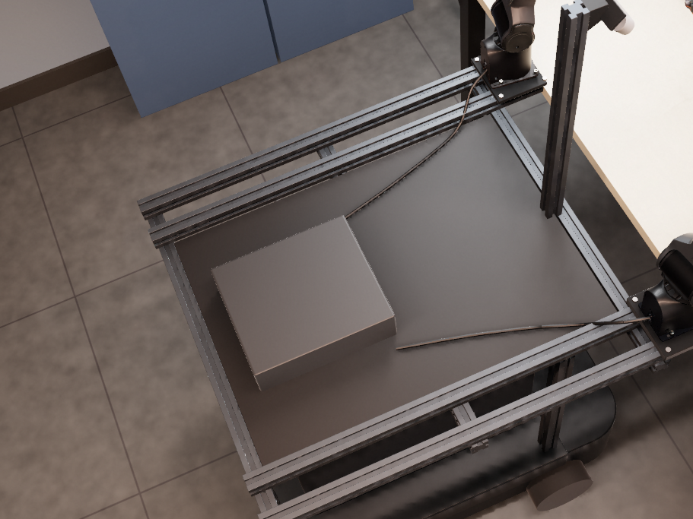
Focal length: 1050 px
Compared to the spot at (481,320), how much farther from the lens is the spot at (85,349)? -> approx. 0.90 metres
Compared to the spot at (484,340), how much farther from the lens is the spot at (386,50)? -> approx. 1.32 metres
Quick one: depth of the spot at (552,258)? -> approx. 1.88 metres
So how far away from us is the spot at (638,77) in this picture? -> approx. 2.05 metres
